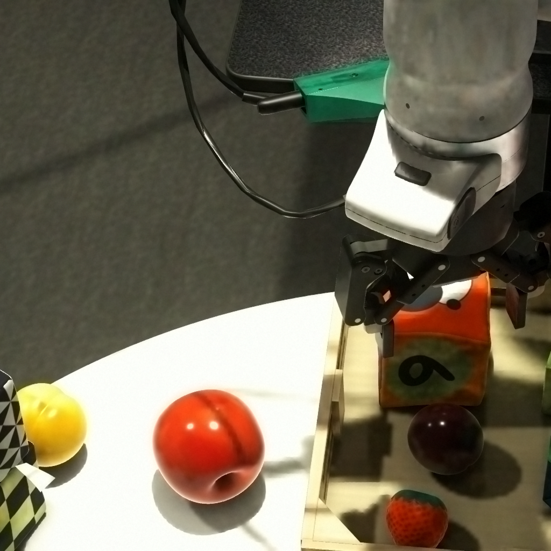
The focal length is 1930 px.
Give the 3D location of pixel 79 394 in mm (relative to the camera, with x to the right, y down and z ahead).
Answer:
(-148, 89, 1452)

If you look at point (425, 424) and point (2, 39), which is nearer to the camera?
point (425, 424)

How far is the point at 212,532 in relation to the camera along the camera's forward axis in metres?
1.363

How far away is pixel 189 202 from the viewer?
262.1 centimetres

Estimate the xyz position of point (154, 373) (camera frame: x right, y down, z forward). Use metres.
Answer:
(-0.092, 0.074, 1.463)

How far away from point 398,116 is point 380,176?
0.036 m

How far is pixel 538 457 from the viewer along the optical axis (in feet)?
4.558

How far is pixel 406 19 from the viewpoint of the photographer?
105.5 cm

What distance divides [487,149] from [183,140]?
5.313ft

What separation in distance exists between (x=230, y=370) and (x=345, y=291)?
0.260 m

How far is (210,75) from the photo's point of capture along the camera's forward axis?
279.3 cm

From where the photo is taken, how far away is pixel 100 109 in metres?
2.754

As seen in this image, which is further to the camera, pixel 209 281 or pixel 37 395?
pixel 209 281

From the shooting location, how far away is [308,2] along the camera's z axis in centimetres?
170.2

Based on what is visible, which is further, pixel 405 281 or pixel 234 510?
pixel 234 510

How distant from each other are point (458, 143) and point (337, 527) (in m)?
0.319

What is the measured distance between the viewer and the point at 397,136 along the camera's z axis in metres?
1.123
